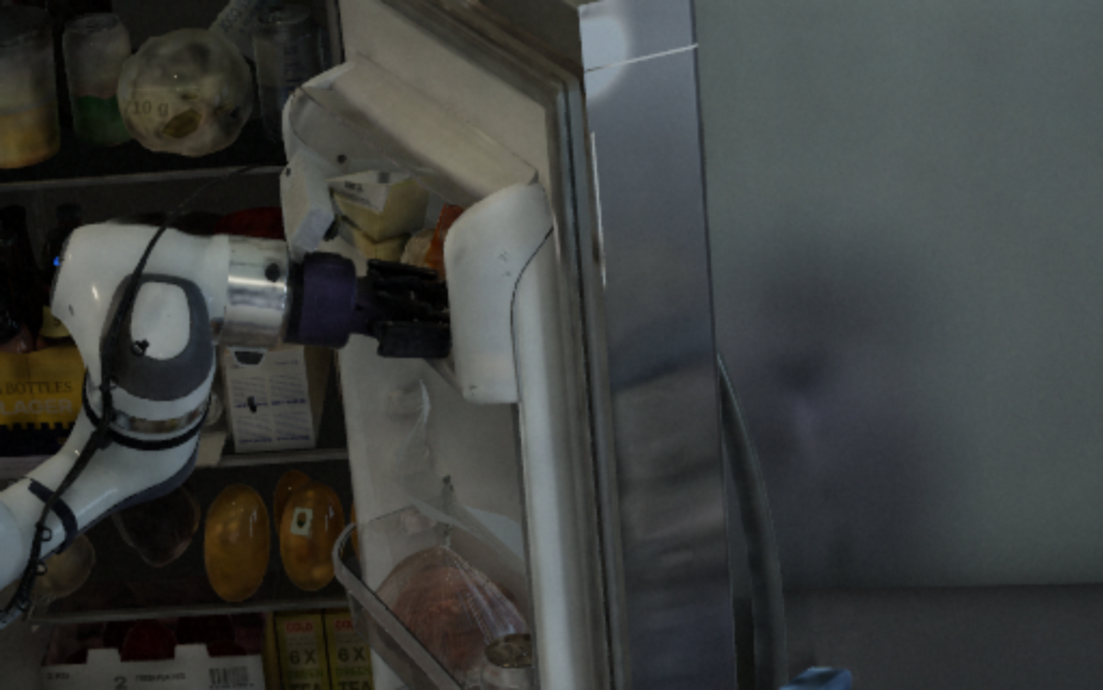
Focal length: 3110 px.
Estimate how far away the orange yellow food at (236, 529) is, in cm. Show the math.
Real size: about 12.5 cm
Opposite edges: (236, 483), (236, 601)
Size in the image = 601 - 483 = 118 px
Depth = focal length * real size / size in the image = 3110 * 12.5 / 118 = 329.4 cm
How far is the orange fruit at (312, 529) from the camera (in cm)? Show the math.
Real size: about 11.5 cm
Opposite edges: (312, 481), (312, 590)
Size in the image = 590 - 481 = 109 px
Depth = focal length * real size / size in the image = 3110 * 11.5 / 109 = 328.1 cm
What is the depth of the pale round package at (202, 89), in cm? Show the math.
Real size: about 13.1 cm
Opposite edges: (118, 106), (251, 80)
Size in the image = sqrt((251 - 118)^2 + (106 - 80)^2) = 136 px
Depth = focal length * real size / size in the image = 3110 * 13.1 / 136 = 299.6 cm
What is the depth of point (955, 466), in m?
3.645
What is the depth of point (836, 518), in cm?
368.3
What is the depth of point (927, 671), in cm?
354.5
